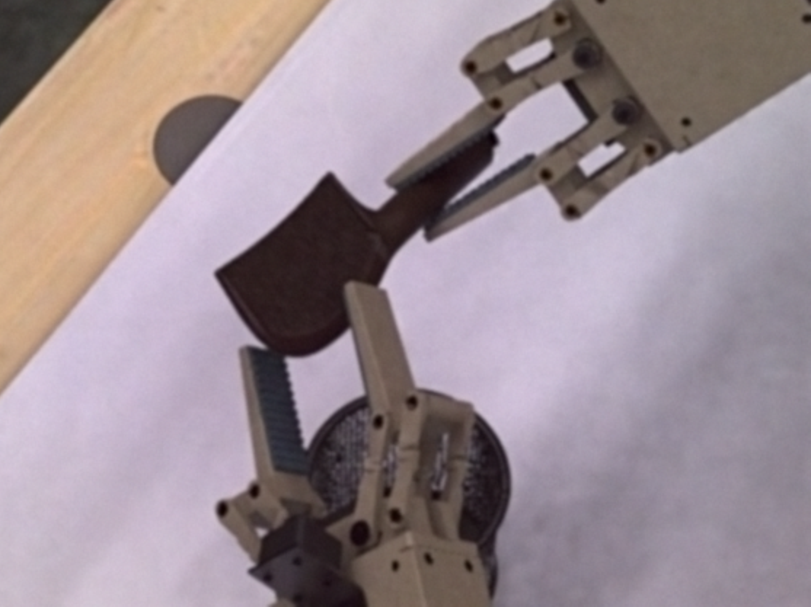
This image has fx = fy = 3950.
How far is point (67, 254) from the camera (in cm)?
189.9
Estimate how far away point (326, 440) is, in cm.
171.4
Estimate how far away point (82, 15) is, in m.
2.683
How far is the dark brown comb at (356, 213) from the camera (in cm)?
162.4
